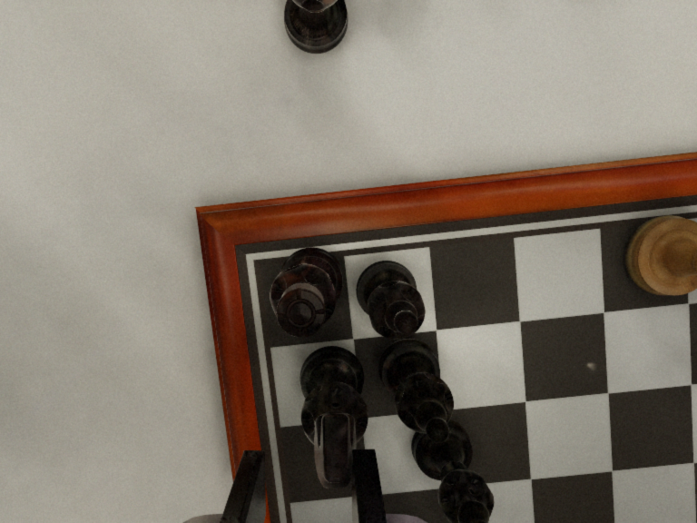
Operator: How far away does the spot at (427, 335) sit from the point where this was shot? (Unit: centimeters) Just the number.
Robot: 23.0
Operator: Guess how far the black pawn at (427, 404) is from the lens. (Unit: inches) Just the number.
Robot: 6.9
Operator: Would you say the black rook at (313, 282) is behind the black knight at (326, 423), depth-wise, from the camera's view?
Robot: yep
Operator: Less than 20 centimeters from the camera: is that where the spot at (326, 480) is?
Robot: yep
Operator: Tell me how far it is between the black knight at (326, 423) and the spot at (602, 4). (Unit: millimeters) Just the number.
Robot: 229
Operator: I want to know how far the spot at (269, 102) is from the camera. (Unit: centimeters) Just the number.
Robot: 23.5
